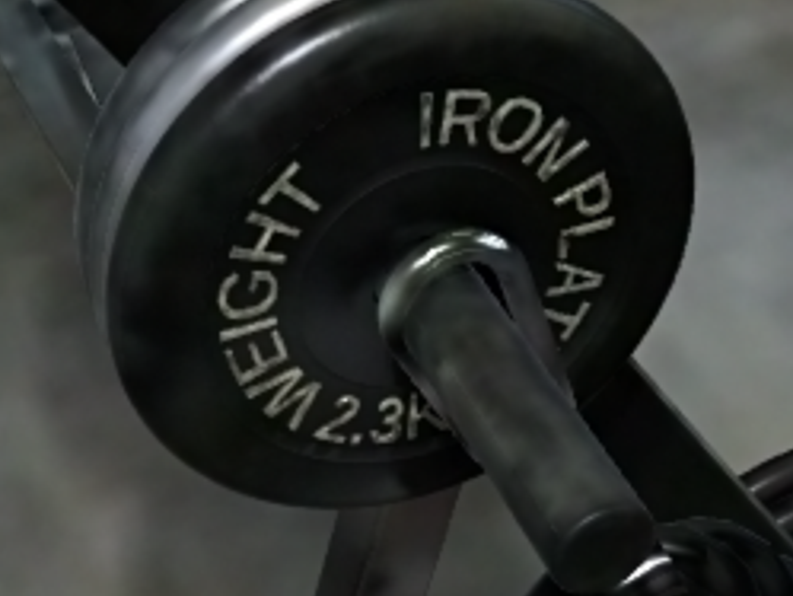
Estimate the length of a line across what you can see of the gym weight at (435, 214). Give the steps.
True span ≈ 16.0 cm
Edge pixels: (137, 414), (658, 66)
Span in pixels = √((658 - 137)² + (414 - 66)²) = 627 px
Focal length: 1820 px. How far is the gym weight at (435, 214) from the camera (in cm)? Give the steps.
Distance = focal length × true span / span in pixels = 1820 × 16.0 / 627 = 46.4 cm
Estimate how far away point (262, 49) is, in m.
0.43
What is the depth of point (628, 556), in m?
0.40
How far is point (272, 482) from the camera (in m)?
0.50
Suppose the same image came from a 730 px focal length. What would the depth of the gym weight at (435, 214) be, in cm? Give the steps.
Distance = focal length × true span / span in pixels = 730 × 16.0 / 627 = 18.6 cm
